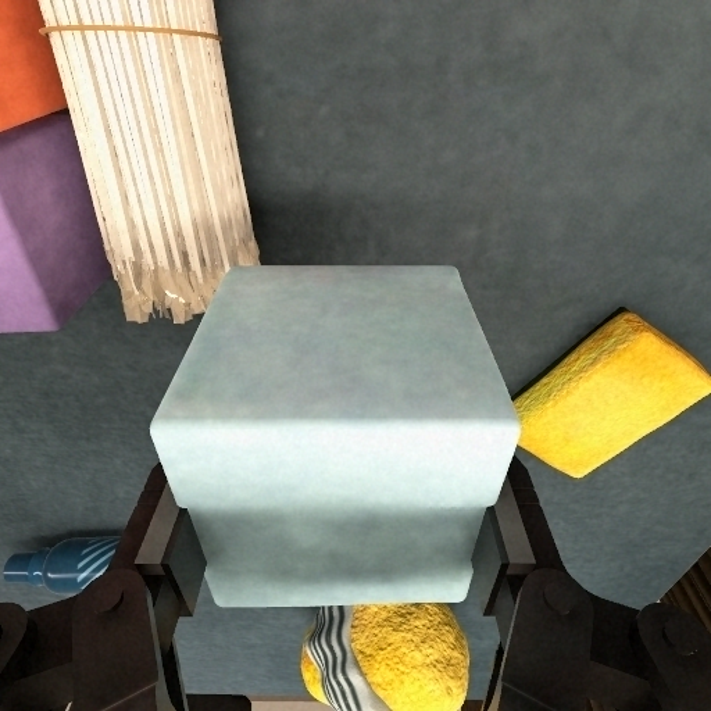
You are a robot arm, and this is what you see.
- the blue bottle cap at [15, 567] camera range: 38 centimetres
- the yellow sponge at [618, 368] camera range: 25 centimetres
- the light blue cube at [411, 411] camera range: 9 centimetres
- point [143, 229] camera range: 18 centimetres
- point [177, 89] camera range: 16 centimetres
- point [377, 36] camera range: 18 centimetres
